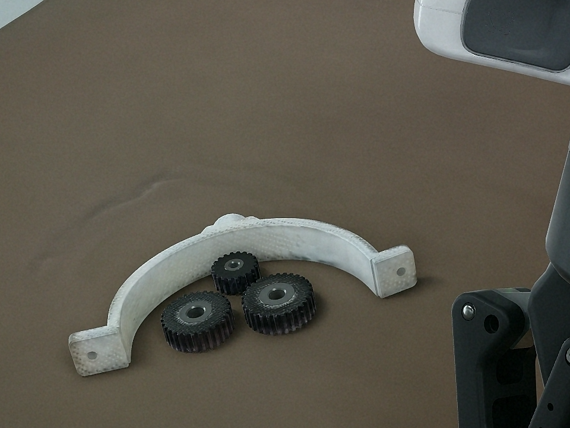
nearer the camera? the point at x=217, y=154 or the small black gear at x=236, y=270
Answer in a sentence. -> Looking at the point at x=217, y=154 and the small black gear at x=236, y=270, the camera sits closer to the small black gear at x=236, y=270.
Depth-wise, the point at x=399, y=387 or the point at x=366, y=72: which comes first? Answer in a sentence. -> Of the point at x=366, y=72 and the point at x=399, y=387, the one nearer the lens is the point at x=399, y=387.
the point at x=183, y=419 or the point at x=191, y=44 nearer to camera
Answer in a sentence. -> Between the point at x=183, y=419 and the point at x=191, y=44, the one that comes first in depth is the point at x=183, y=419.
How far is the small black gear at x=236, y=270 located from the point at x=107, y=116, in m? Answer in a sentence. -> Between the small black gear at x=236, y=270 and the point at x=107, y=116, the distance is 0.206 meters.
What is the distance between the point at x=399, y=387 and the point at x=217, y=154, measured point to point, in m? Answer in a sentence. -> The direct distance between the point at x=399, y=387 and the point at x=217, y=154 works out to 0.226 meters.
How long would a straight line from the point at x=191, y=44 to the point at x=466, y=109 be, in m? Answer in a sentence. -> Going straight from the point at x=191, y=44 to the point at x=466, y=109 covers 0.206 meters.
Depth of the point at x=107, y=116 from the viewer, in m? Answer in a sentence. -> The point at x=107, y=116 has a depth from the camera of 0.831 meters.
